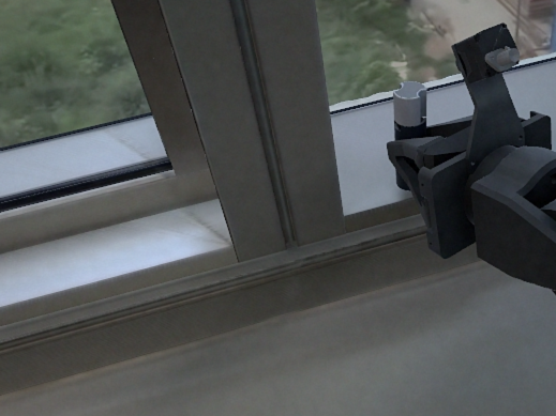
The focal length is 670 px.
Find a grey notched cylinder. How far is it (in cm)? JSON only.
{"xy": [411, 102], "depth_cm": 46.4}
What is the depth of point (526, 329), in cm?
75.2
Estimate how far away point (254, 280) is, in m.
0.541
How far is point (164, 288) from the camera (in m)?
0.512
